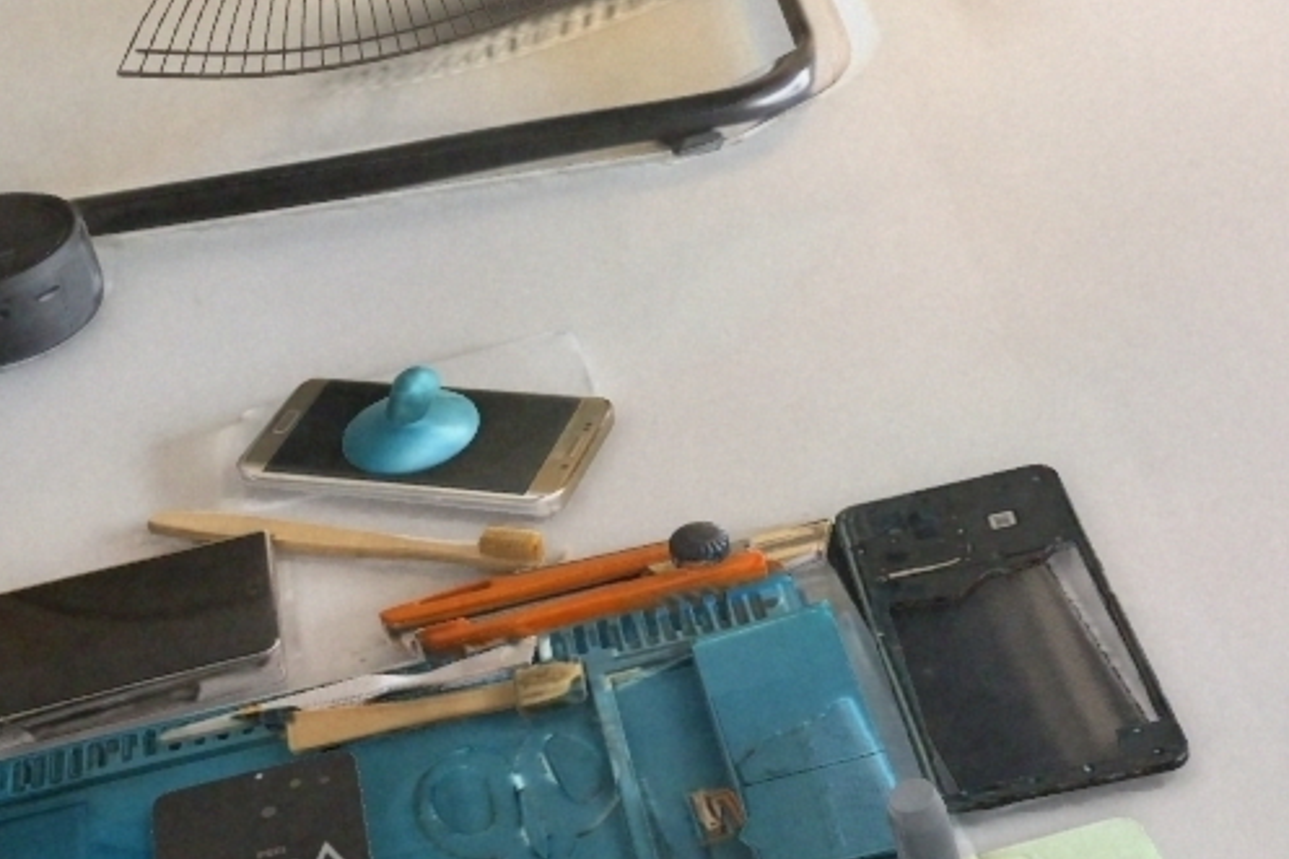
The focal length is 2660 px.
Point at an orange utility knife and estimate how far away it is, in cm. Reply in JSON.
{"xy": [639, 574], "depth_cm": 96.0}
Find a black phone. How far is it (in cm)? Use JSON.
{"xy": [224, 647], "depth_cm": 95.4}
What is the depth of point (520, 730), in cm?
90.8
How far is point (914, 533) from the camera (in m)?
0.957
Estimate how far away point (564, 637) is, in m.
0.940
